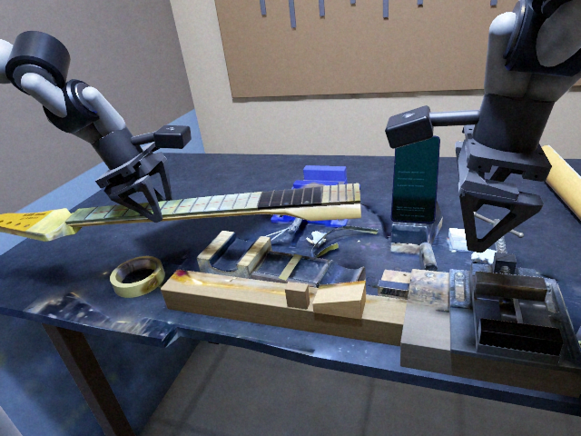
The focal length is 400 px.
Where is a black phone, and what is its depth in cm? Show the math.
Pixel: (415, 193)
Endpoints: (393, 177), (437, 180)
Size in pixels = √((437 - 393)² + (180 - 177)²) = 44 px
True size ≈ 7.3 cm
Distance = focal length × true size / size in pixels = 400 × 7.3 / 44 = 66.4 cm
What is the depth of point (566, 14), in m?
0.25
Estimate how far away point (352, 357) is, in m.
0.54
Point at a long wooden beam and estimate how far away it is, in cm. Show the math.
Pixel: (241, 303)
Endpoints: (169, 279), (404, 317)
Size in pixels = √((404 - 169)² + (317 - 279)²) = 238 px
True size ≈ 37.0 cm
Distance = focal length × true size / size in pixels = 400 × 37.0 / 238 = 62.2 cm
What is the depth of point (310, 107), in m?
1.42
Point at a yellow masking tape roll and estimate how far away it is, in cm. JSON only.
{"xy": [148, 287], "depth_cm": 70.0}
